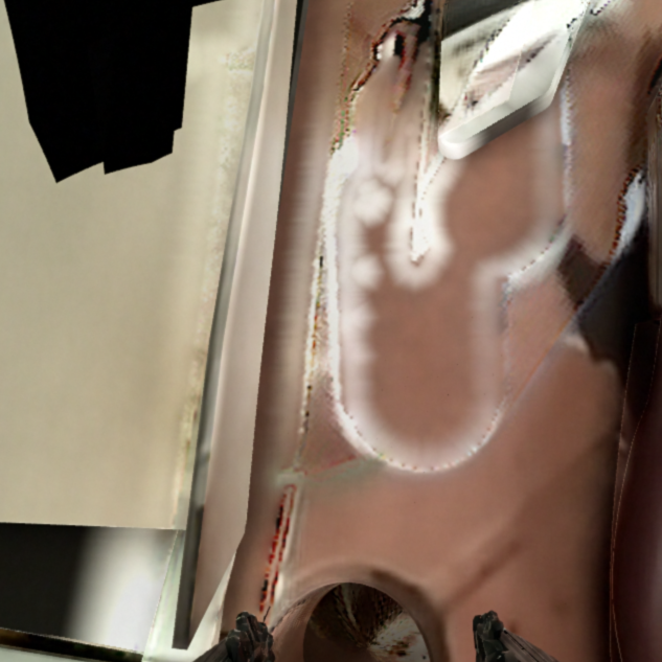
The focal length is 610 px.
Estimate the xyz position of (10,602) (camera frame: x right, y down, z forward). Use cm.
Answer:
(-7.4, 6.3, 14.8)

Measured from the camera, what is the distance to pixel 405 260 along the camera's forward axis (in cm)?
16.8

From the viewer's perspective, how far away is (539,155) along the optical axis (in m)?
0.171

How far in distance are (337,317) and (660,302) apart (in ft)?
0.265

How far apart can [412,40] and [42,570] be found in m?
0.182

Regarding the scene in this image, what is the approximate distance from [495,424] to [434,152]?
0.266 ft

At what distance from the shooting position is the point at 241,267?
10.9cm

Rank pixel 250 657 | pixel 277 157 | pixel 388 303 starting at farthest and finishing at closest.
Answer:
pixel 388 303
pixel 277 157
pixel 250 657

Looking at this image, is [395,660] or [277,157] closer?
[277,157]

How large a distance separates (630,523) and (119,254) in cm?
13.3

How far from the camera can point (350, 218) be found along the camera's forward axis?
0.175 metres

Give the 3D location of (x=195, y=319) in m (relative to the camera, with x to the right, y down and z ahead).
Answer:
(-0.033, -0.003, 0.150)

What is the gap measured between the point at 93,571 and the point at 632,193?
0.548ft

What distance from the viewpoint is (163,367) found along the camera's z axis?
14.9 cm

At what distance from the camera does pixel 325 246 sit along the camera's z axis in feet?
0.569

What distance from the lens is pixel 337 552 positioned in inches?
5.80

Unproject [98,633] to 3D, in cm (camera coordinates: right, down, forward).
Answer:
(-5.2, 6.8, 14.3)

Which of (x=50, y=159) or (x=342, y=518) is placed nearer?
(x=50, y=159)

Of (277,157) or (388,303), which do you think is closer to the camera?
(277,157)

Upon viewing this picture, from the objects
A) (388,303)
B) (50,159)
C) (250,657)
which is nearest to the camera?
(50,159)

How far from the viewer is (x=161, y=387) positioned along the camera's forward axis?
0.485 ft

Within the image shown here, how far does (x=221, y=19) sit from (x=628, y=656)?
17.9cm

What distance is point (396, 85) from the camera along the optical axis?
0.187 meters
